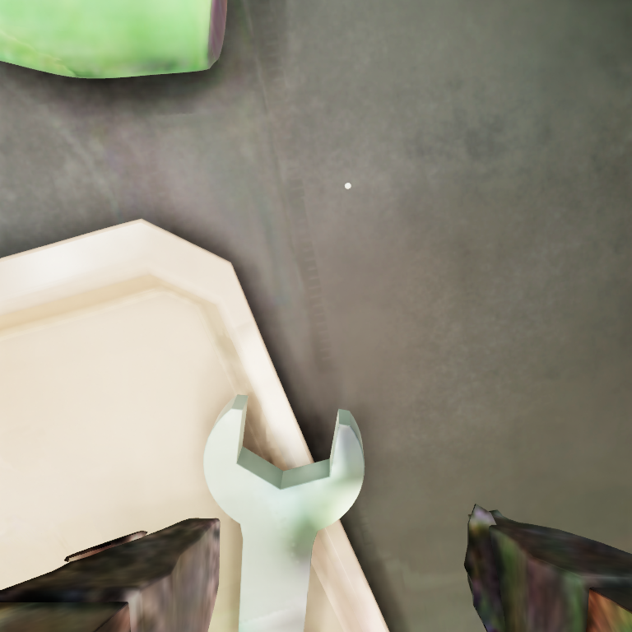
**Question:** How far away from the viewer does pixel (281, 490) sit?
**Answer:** 13.2 cm

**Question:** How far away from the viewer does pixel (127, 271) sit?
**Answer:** 12.5 cm

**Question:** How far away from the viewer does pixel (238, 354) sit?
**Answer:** 13.4 cm

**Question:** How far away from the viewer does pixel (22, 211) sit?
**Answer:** 13.2 cm

